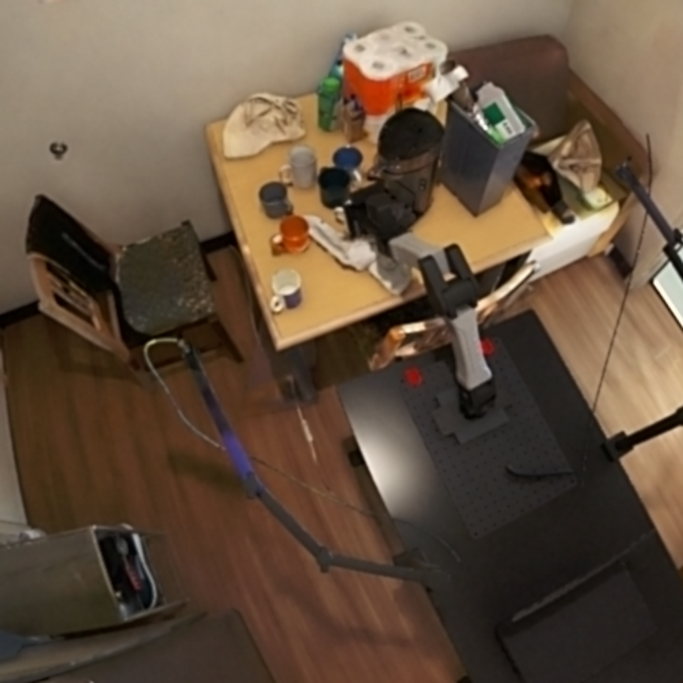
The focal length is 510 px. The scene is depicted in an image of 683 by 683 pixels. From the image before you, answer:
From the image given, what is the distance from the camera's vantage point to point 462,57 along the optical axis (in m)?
1.68

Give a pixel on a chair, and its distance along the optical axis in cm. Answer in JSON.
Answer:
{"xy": [153, 291], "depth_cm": 176.9}

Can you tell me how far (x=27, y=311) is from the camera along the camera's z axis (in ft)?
7.31

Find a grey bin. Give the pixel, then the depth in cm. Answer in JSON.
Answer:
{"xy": [471, 147], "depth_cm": 127.8}

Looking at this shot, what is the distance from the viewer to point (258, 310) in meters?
2.26

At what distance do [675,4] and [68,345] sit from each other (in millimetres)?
2936

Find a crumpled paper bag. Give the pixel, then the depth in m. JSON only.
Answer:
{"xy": [584, 173], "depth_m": 1.781}

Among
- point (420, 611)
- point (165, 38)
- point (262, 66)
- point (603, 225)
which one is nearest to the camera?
point (165, 38)

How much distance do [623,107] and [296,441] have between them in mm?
1954

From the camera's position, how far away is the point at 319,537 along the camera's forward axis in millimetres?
1897

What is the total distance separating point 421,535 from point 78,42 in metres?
1.64

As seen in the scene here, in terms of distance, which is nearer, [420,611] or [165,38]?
[165,38]

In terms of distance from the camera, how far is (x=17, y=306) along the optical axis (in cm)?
216.3

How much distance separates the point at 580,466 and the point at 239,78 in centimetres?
160.3

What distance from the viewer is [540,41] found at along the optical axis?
172.5 cm

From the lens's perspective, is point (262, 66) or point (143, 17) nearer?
point (143, 17)

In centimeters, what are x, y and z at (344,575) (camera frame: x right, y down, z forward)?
(-0.9, 91.4, 183.8)

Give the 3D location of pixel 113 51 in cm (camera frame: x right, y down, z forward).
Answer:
(-72.9, -83.3, 125.9)

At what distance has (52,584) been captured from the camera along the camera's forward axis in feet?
4.09

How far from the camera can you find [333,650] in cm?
172.7

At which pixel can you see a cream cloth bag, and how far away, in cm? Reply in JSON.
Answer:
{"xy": [241, 138], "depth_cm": 156.9}
